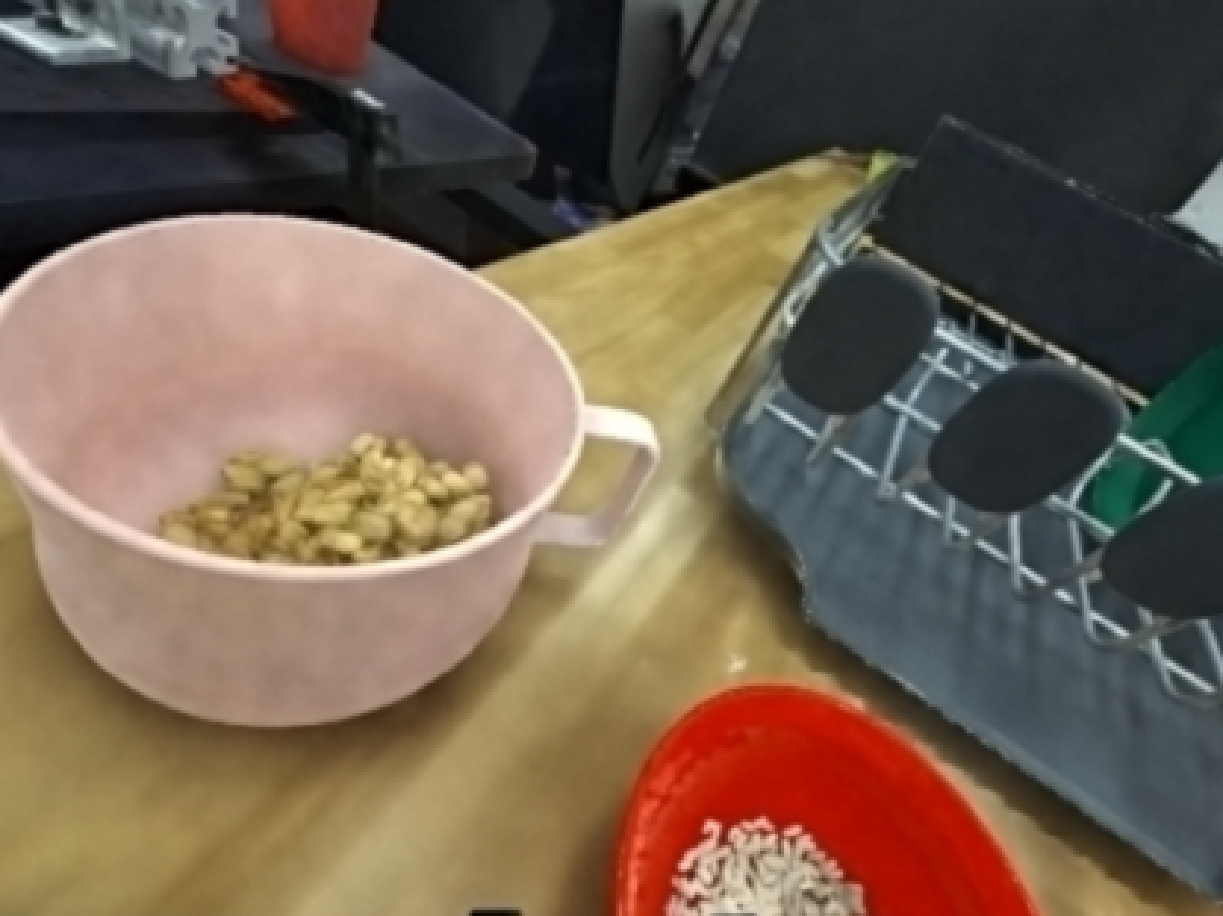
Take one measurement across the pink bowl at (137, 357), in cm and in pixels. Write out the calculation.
Actual size ≈ 13.6 cm
Edge pixels: (115, 230), (465, 655)
Apparent size = sqrt((465 - 115)^2 + (655 - 230)^2) = 551 px
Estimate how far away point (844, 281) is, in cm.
19.7
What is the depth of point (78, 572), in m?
0.122
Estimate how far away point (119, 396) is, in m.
0.175
